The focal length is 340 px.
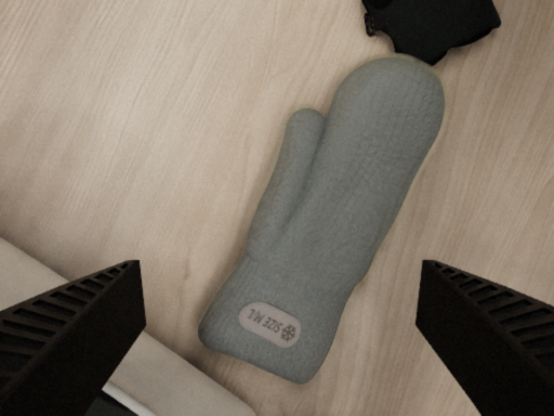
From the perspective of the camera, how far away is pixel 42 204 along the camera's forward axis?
217 mm

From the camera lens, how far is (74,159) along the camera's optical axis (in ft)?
0.722

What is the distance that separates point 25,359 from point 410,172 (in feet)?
0.690

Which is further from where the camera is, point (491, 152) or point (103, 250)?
point (491, 152)

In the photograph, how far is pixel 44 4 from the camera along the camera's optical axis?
219mm

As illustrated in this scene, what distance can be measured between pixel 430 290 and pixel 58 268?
0.218 metres

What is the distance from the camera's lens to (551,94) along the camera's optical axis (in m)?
0.267

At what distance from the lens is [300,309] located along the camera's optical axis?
206 mm

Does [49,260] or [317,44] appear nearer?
[49,260]

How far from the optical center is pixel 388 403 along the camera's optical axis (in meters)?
0.247

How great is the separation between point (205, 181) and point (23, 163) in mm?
114

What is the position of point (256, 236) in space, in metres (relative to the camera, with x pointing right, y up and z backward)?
(-0.012, -0.017, -0.202)

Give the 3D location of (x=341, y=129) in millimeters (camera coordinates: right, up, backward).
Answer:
(40, 49, -210)

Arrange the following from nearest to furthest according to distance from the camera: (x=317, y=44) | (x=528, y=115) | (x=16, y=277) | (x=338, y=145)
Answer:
1. (x=16, y=277)
2. (x=338, y=145)
3. (x=317, y=44)
4. (x=528, y=115)

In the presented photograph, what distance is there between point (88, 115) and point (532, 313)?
0.249m

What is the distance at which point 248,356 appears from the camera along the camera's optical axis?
0.205 metres

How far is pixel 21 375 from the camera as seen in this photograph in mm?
69
